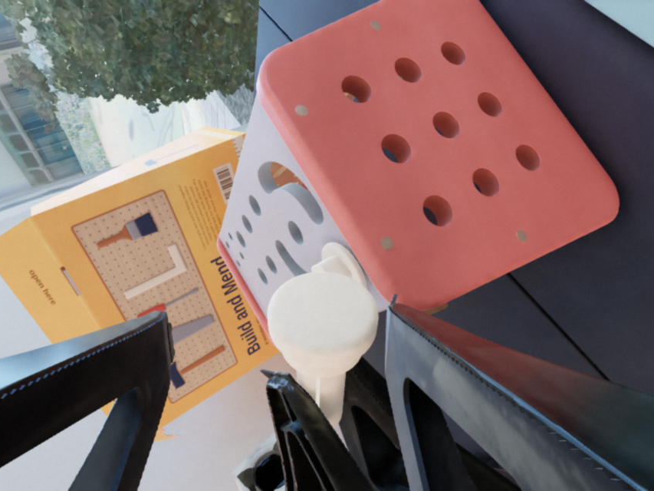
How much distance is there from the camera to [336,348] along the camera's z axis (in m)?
0.088

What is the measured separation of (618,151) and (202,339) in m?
0.584

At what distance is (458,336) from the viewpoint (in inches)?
2.49

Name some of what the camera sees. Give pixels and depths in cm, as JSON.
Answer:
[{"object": "white plastic bolt", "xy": [314, 334], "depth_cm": 9.0}]

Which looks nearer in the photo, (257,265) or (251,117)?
(251,117)

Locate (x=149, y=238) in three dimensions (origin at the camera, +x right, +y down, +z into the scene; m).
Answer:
(-0.244, -0.010, 0.550)

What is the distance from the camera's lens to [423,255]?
0.587 ft

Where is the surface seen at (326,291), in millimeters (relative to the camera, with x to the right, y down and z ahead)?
(0, 11, 100)

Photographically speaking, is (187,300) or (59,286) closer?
(59,286)

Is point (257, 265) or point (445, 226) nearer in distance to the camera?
point (445, 226)

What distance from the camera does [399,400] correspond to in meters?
0.081

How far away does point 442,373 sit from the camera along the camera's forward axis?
2.28 inches

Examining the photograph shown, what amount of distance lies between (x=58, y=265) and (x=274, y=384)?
0.499 m

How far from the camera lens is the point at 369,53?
207 millimetres

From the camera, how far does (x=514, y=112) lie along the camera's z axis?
0.228 m

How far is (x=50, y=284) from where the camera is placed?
0.498m

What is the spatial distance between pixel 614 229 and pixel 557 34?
115 mm

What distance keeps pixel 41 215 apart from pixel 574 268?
537 millimetres
